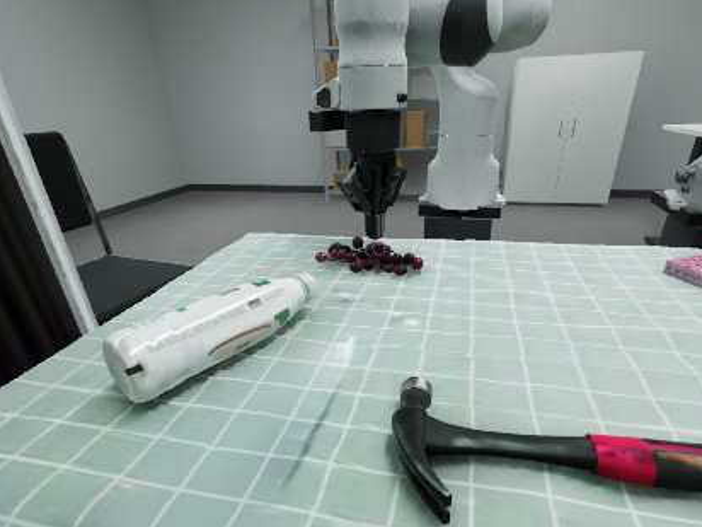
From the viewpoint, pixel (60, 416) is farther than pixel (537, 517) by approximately 11.4cm.
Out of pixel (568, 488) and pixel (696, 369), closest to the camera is pixel (568, 488).
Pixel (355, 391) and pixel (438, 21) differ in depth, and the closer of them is pixel (355, 391).
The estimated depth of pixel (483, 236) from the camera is 85.0cm.
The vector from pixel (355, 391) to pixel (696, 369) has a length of 30.5cm.
